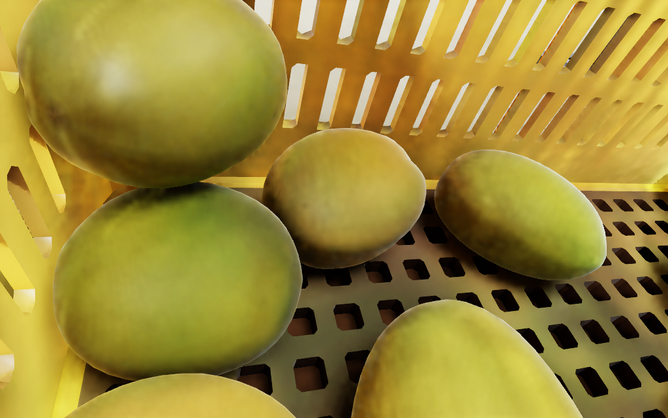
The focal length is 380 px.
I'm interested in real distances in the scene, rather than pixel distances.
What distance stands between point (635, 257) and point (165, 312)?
242 millimetres

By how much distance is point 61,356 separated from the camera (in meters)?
0.11

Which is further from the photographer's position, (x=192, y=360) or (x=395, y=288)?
(x=395, y=288)

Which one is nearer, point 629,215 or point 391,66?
point 391,66

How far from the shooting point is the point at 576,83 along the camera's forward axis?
18.5 centimetres

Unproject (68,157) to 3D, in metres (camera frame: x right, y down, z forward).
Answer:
(-0.061, -0.012, 0.088)

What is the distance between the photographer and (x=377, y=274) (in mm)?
175

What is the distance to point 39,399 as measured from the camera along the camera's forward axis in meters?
0.10

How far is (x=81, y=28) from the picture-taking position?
0.244 feet

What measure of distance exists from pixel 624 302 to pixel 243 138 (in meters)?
0.20

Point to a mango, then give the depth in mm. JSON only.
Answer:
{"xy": [527, 215], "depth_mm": 154}

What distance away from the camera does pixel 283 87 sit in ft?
0.37

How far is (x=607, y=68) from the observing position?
0.600 feet

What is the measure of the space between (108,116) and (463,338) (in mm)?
95

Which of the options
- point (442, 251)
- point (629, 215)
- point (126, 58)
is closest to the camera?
point (126, 58)

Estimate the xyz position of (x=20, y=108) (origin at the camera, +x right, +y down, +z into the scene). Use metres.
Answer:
(-0.072, -0.023, 0.088)

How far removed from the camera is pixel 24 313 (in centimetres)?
9.1

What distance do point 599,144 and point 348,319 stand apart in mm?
189
